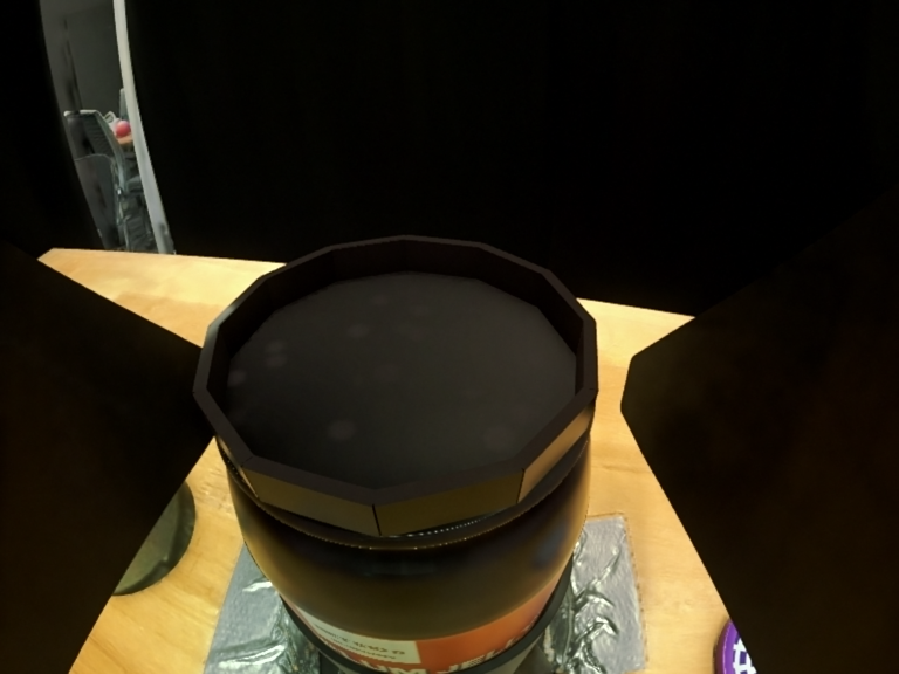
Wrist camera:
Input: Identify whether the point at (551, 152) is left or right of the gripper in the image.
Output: right
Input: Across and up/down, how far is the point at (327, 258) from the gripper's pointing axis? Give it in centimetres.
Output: left: 2 centimetres, up: 2 centimetres
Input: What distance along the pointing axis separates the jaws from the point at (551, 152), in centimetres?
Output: approximately 42 centimetres
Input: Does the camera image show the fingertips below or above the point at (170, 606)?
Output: above
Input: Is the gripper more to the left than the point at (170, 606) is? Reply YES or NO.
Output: NO
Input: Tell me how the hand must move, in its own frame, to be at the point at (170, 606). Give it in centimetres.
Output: left: 11 centimetres, down: 12 centimetres, forward: 1 centimetre
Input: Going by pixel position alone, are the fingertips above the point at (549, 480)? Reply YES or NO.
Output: YES
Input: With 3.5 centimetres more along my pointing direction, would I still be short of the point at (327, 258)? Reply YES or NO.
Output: NO
